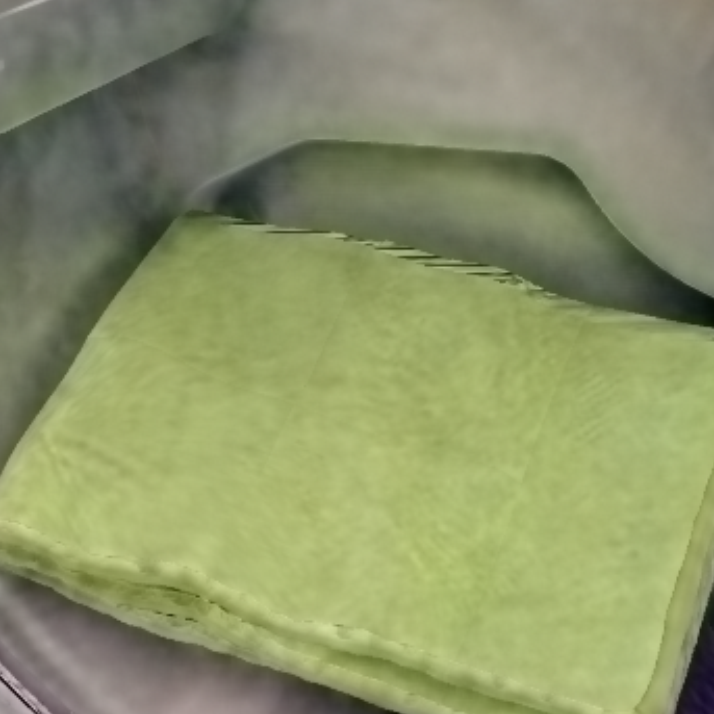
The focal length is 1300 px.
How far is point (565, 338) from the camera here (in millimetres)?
194

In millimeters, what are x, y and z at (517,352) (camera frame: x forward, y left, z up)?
(192, -24, 1)

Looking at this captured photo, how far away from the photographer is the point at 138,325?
196 millimetres

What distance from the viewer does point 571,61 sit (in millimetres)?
183

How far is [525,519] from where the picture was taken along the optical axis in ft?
0.60

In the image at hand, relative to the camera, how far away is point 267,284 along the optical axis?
0.671ft

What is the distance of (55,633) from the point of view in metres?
0.19

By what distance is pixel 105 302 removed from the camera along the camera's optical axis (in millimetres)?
217

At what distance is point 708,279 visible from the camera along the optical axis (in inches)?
7.51

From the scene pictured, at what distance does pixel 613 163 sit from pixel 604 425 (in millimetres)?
38

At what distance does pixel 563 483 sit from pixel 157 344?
0.204 feet

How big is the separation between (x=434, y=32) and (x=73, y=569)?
9.0 centimetres

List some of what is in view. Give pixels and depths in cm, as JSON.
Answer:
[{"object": "green towel", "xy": [448, 469], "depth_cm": 18.3}]

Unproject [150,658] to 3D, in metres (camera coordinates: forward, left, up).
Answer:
(0.201, 0.031, -0.046)
